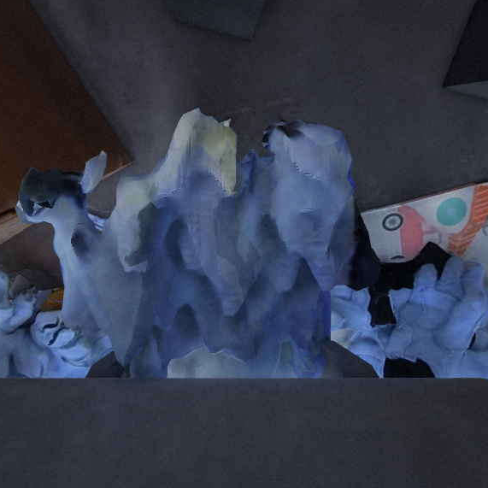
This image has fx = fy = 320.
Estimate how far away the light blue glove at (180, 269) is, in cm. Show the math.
Actual size ≈ 13.0 cm
Endpoints: (60, 313), (357, 207)
Apparent size = √((357 - 60)² + (313 - 207)²) = 315 px
Depth = focal length · actual size / apparent size = 320 · 13.0 / 315 = 13.2 cm
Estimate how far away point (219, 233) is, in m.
0.12
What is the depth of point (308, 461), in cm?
8.5
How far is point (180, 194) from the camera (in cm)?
11.9
